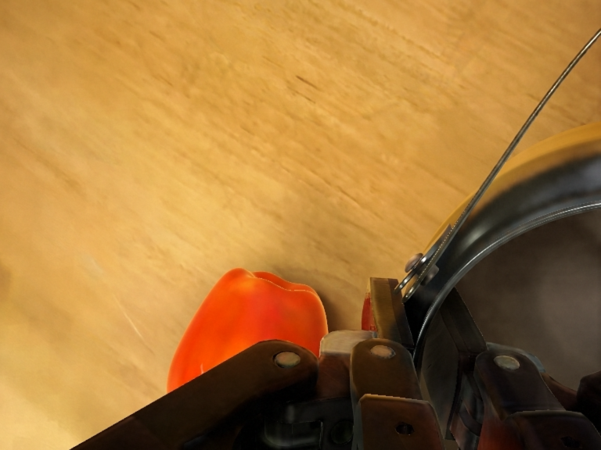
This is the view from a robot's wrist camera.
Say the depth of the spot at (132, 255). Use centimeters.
35.0 cm.
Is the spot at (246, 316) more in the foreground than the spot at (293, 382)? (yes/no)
No.
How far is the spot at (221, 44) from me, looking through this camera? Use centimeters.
30.0 cm.
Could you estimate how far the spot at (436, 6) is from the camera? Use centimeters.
26.2 cm.
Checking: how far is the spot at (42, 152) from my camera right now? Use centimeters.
35.5 cm.
